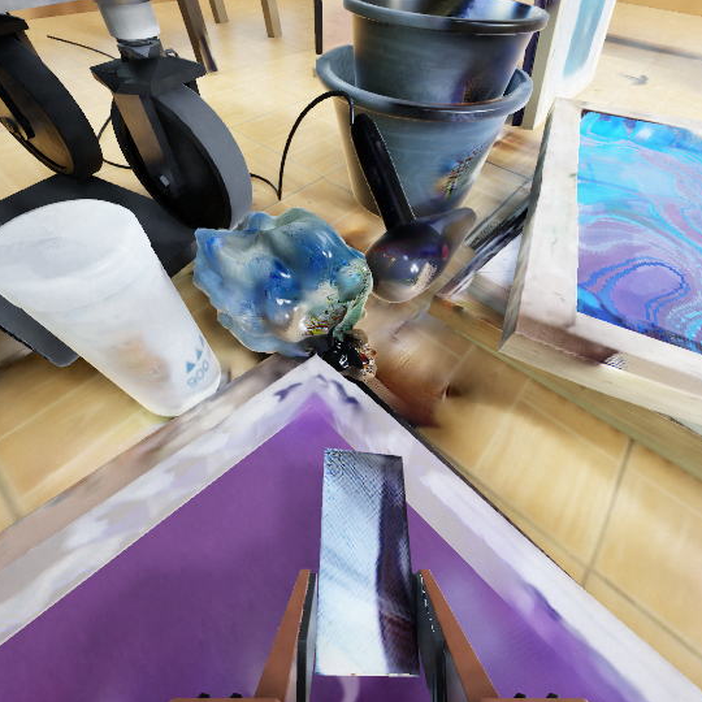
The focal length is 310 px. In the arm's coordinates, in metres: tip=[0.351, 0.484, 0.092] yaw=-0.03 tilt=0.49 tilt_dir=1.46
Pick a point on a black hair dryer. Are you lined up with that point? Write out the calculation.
Black hair dryer: pixel (397, 281)
Where the gripper would land: (350, 584)
Error right in the picture ≈ 0.056 m
Error up in the picture ≈ 0.288 m
Picture right, in the arm's axes = (cos(yaw), sin(yaw)) = (cos(-0.03), sin(-0.03)) = (1.000, -0.030)
Picture up, in the arm's axes = (-sin(yaw), cos(yaw)) = (0.030, 1.000)
Move = error right · picture right + error up · picture up = 0.056 · (1.000, -0.030) + 0.288 · (0.030, 1.000) = (0.065, 0.286) m
Target = tip + move = (0.351, 0.484) + (0.065, 0.286) = (0.416, 0.770) m
Length of the move = √(0.065² + 0.286²) = 0.293 m
Lined up (within 0.02 m)? 0.293 ≥ 0.02, so no
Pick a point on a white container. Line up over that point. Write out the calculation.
White container: pixel (173, 355)
Where the gripper would land: (350, 584)
Error right in the picture ≈ -0.154 m
Error up in the picture ≈ 0.157 m
Picture right, in the arm's axes = (cos(yaw), sin(yaw)) = (cos(-0.03), sin(-0.03)) = (1.000, -0.030)
Picture up, in the arm's axes = (-sin(yaw), cos(yaw)) = (0.030, 1.000)
Move = error right · picture right + error up · picture up = -0.154 · (1.000, -0.030) + 0.157 · (0.030, 1.000) = (-0.149, 0.162) m
Target = tip + move = (0.351, 0.484) + (-0.149, 0.162) = (0.202, 0.646) m
Length of the move = √((-0.149)² + 0.162²) = 0.220 m
Lined up to begin with (within 0.02 m)? 0.220 ≥ 0.02, so no
